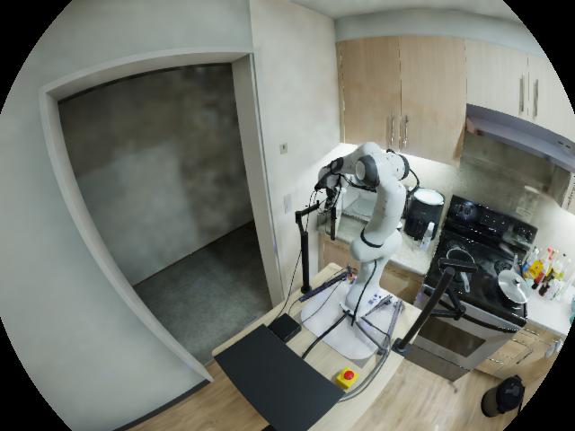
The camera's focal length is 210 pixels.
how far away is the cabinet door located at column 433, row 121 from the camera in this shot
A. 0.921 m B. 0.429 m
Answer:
A.
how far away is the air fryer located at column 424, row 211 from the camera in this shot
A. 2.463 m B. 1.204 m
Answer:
B.
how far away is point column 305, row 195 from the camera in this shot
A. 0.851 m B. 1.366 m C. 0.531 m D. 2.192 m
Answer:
B.
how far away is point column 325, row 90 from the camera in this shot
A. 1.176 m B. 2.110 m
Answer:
A.
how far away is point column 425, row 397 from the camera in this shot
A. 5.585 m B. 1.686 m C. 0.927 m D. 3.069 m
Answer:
C.
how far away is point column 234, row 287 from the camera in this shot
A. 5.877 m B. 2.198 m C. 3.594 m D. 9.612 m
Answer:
B.
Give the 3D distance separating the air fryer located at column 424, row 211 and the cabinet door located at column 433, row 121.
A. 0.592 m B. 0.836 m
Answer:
A.
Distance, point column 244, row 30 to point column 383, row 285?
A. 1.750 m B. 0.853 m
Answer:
A.
